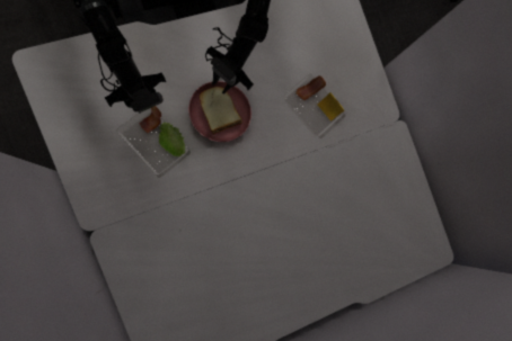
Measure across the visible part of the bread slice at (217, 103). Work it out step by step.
Actual size ≈ 13.6 cm
Edge pixels: (211, 87), (226, 125)
Apparent size = √((226 − 211)² + (125 − 87)²) = 41 px
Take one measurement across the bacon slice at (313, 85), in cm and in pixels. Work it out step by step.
Actual size ≈ 10.7 cm
Edge pixels: (298, 96), (323, 79)
Apparent size = √((323 − 298)² + (96 − 79)²) = 30 px
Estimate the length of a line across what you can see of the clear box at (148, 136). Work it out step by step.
Actual size ≈ 20.4 cm
Edge pixels: (131, 117), (175, 166)
Apparent size = √((175 − 131)² + (166 − 117)²) = 66 px
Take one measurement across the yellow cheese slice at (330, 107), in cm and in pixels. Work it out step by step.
Actual size ≈ 8.0 cm
Edge pixels: (323, 98), (337, 115)
Apparent size = √((337 − 323)² + (115 − 98)²) = 22 px
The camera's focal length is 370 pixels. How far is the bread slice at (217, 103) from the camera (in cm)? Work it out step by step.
Distance from the camera = focal length × actual size / apparent size = 370 × 13.6 / 41 = 122.7 cm
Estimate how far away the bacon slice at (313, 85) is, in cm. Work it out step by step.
Distance from the camera = focal length × actual size / apparent size = 370 × 10.7 / 30 = 132.0 cm
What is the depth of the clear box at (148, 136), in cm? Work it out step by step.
Distance from the camera = focal length × actual size / apparent size = 370 × 20.4 / 66 = 114.4 cm
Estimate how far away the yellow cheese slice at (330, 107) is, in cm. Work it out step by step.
Distance from the camera = focal length × actual size / apparent size = 370 × 8.0 / 22 = 134.5 cm
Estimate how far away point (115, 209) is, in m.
1.176
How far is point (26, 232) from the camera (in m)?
0.798
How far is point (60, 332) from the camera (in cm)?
77.1
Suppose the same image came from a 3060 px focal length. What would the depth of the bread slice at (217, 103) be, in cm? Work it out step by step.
Distance from the camera = focal length × actual size / apparent size = 3060 × 13.6 / 41 = 1015.0 cm
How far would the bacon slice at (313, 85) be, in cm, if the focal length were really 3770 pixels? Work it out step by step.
Distance from the camera = focal length × actual size / apparent size = 3770 × 10.7 / 30 = 1344.6 cm
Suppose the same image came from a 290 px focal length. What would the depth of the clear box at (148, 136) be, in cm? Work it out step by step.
Distance from the camera = focal length × actual size / apparent size = 290 × 20.4 / 66 = 89.6 cm
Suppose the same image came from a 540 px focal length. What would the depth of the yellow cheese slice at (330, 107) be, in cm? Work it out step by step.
Distance from the camera = focal length × actual size / apparent size = 540 × 8.0 / 22 = 196.4 cm
